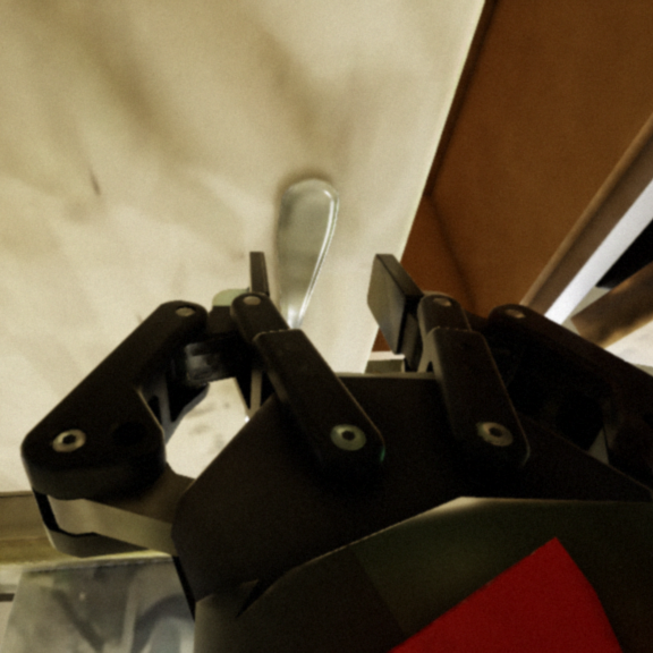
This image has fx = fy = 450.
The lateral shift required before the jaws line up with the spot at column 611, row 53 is 15.4 cm right.
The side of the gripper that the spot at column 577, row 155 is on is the right.
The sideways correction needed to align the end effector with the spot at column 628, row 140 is 15.4 cm right.
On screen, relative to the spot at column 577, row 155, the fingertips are lower.
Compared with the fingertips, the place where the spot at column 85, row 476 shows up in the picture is lower.
